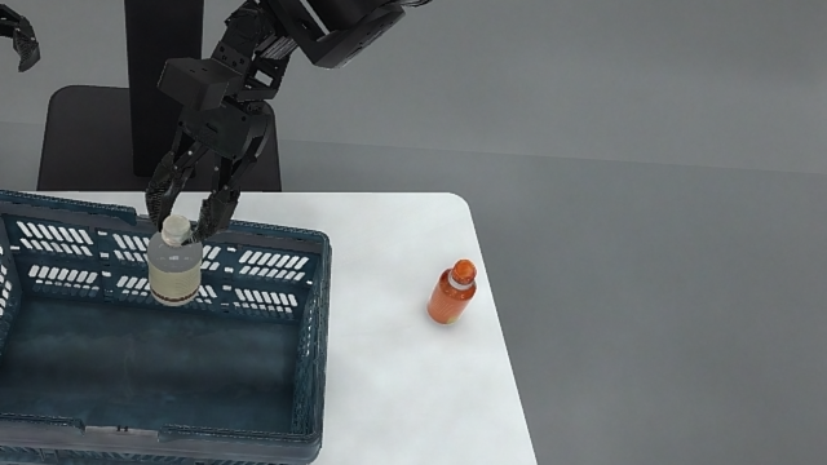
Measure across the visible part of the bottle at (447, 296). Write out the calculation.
Real span ≈ 6.2 cm
Endpoints: (433, 288), (465, 307)
Span in pixels = √((465 − 433)² + (307 − 288)²) = 37 px
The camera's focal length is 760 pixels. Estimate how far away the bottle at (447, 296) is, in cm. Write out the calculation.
Distance from the camera = focal length × real span / span in pixels = 760 × 6.2 / 37 = 127.4 cm
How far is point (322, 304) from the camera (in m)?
0.959
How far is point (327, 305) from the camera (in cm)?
98.1
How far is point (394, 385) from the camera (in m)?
1.202
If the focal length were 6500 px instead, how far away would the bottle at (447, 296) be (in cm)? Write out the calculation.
Distance from the camera = focal length × real span / span in pixels = 6500 × 6.2 / 37 = 1089.2 cm
